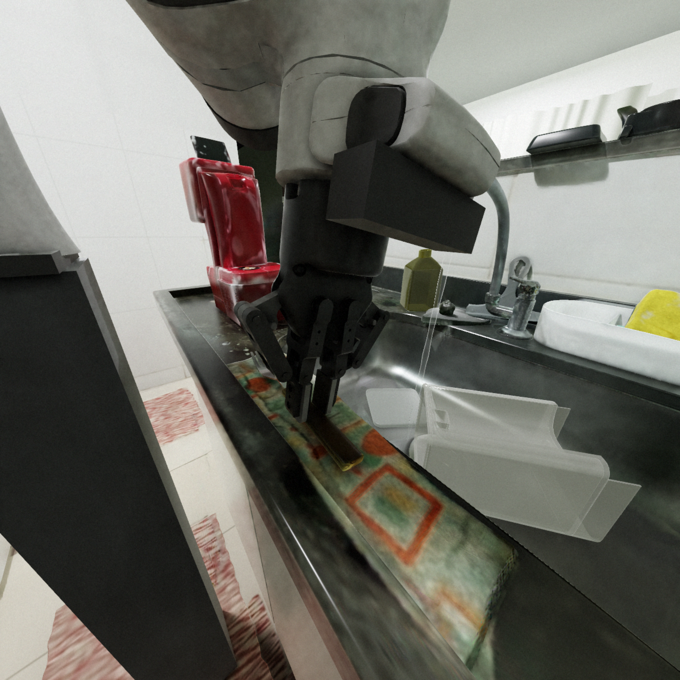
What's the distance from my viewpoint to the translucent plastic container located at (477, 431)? 324mm
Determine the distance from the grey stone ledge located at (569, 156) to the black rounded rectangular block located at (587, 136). 40mm
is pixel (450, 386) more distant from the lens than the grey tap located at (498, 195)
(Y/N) Y
